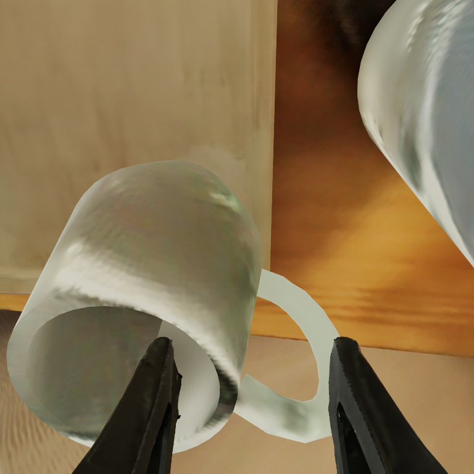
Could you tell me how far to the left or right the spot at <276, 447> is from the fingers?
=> right 2.5 cm
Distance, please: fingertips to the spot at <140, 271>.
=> 4.8 cm
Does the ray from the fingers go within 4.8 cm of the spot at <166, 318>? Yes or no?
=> yes
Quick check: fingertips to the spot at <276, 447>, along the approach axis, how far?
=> 6.9 cm
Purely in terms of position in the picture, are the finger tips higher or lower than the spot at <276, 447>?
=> higher
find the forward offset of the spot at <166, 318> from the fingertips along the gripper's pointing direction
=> 2.1 cm
